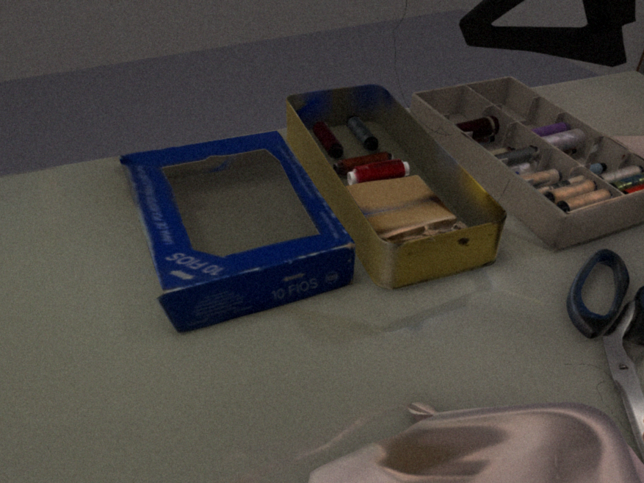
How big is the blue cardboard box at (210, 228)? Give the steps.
Real span ≈ 13.9 cm
Endpoints: (147, 245), (324, 199)
Span in the image = √((324 - 147)² + (245 - 199)²) = 183 px
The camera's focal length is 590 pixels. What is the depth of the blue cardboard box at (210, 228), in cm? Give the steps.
Distance = focal length × real span / span in the image = 590 × 13.9 / 183 = 44.8 cm
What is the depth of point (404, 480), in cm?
26.9
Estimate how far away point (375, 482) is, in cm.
26.8
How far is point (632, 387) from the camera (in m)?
0.379
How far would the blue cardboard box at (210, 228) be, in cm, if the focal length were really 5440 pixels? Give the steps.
Distance = focal length × real span / span in the image = 5440 × 13.9 / 183 = 413.2 cm
